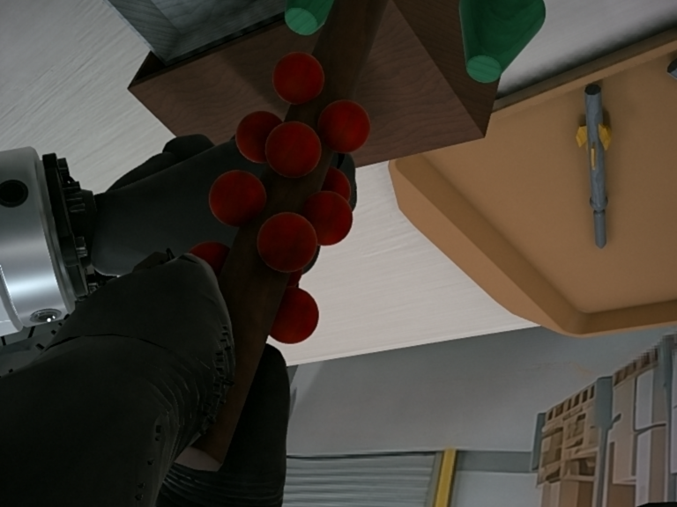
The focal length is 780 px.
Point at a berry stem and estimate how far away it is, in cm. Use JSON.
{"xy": [276, 256], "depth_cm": 11.3}
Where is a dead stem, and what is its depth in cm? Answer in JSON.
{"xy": [596, 139], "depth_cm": 53.9}
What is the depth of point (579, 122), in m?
0.56
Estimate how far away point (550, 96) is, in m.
0.51
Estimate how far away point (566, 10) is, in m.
0.49
